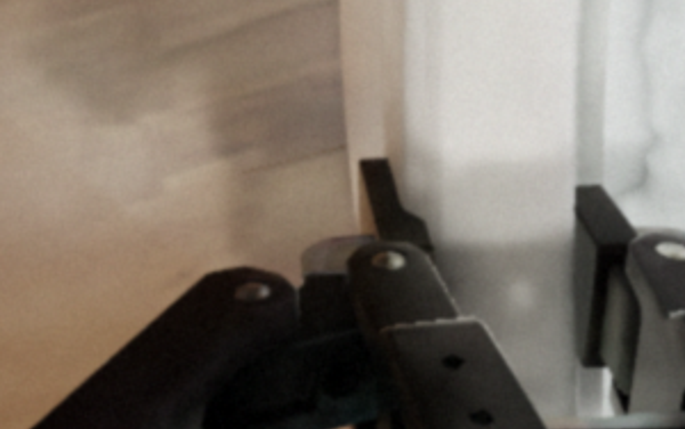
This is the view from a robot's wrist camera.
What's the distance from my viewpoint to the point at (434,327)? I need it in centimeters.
11cm.
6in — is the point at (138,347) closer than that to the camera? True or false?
True.
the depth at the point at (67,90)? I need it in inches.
28in.
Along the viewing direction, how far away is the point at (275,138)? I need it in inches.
29in.
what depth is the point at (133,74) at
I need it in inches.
28in.
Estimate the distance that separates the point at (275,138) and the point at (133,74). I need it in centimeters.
12cm.
